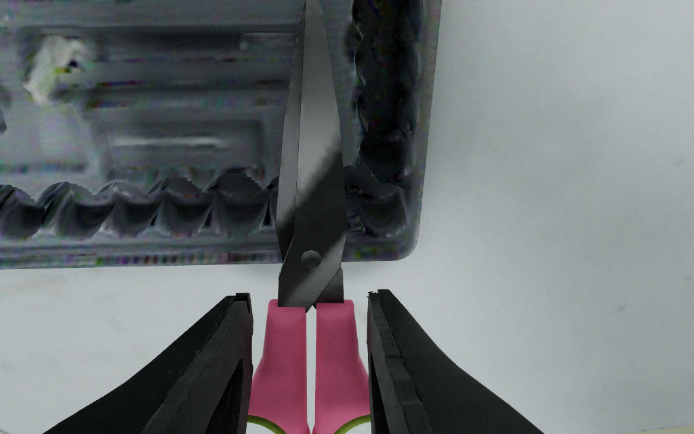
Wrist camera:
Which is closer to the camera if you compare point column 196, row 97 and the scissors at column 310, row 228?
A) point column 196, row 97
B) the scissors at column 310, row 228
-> B) the scissors at column 310, row 228
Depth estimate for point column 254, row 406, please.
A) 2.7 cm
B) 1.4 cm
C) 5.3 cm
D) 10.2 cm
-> D) 10.2 cm
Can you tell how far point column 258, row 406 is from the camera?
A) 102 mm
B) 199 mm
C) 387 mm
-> A) 102 mm
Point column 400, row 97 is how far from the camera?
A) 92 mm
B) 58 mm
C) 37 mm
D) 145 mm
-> D) 145 mm
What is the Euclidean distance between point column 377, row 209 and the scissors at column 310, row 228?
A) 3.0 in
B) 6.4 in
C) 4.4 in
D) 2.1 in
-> A) 3.0 in
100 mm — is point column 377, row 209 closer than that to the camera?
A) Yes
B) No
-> B) No
